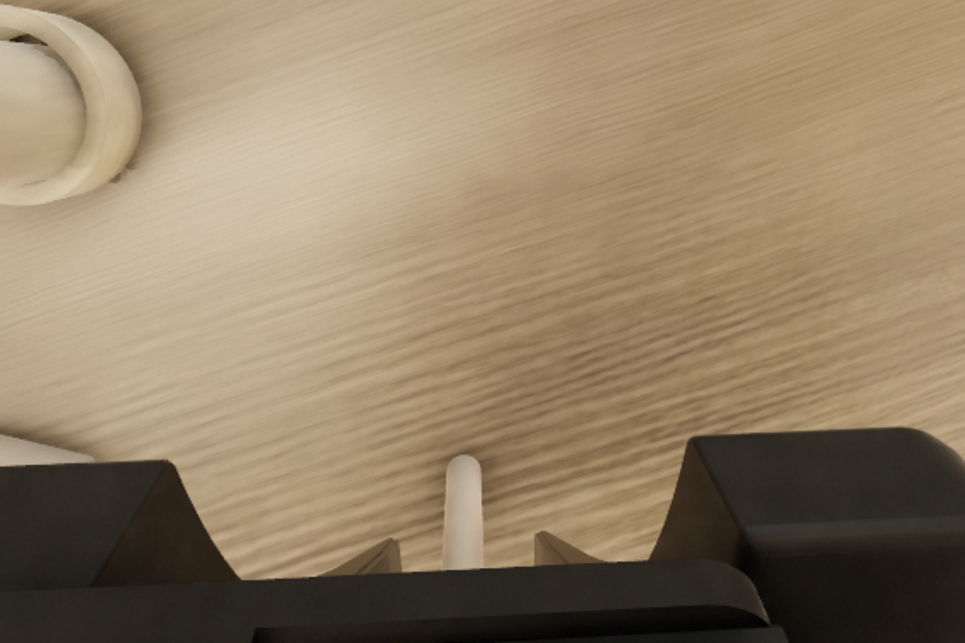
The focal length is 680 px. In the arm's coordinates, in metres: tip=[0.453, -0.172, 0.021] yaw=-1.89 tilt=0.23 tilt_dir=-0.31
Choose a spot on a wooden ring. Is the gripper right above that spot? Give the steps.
Wooden ring: at (104, 131)
Where the gripper would land: (467, 475)
Gap right in the picture: about -0.074 m
Gap up in the picture: about 0.094 m
Picture right, in the arm's axes = (cos(yaw), sin(yaw)) = (cos(-1.89), sin(-1.89)) = (-0.314, -0.949)
Picture up, in the arm's axes = (-sin(yaw), cos(yaw)) = (0.949, -0.314)
Move = gap right * picture right + gap up * picture up = -0.074 * (-0.314, -0.949) + 0.094 * (0.949, -0.314) = (0.112, 0.041) m
Target = tip + move = (0.453, -0.172) + (0.112, 0.041) = (0.565, -0.131) m
Length of the move = sqrt(0.112^2 + 0.041^2) = 0.119 m
Lined up (within 0.02 m)? 0.119 >= 0.02, so no
